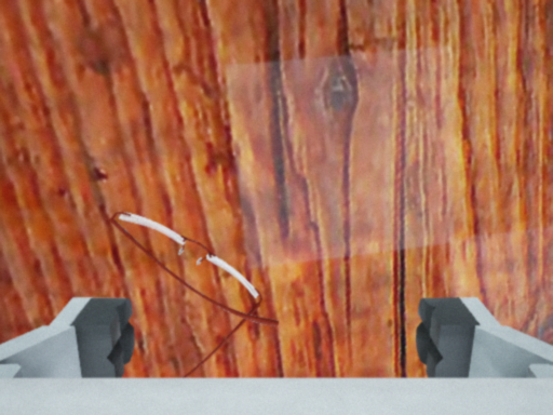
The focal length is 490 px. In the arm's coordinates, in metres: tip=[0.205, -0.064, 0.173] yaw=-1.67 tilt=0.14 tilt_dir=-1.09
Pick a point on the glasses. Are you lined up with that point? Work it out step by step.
Glasses: pixel (164, 229)
Spot straight below the gripper: (238, 179)
Error right in the picture ≈ -0.054 m
Error up in the picture ≈ -0.033 m
Picture right, in the arm's axes = (cos(yaw), sin(yaw)) = (cos(-1.67), sin(-1.67)) = (-0.099, -0.995)
Picture up, in the arm's axes = (-sin(yaw), cos(yaw)) = (0.995, -0.099)
Move = error right × picture right + error up × picture up = -0.054 × (-0.099, -0.995) + (-0.033) × (0.995, -0.099) = (-0.027, 0.057) m
New position = tip + move = (0.205, -0.064) + (-0.027, 0.057) = (0.178, -0.007) m
Distance to move = √((-0.027)² + 0.057²) = 0.063 m
Lined up (within 0.02 m)? 0.063 ≥ 0.02, so no
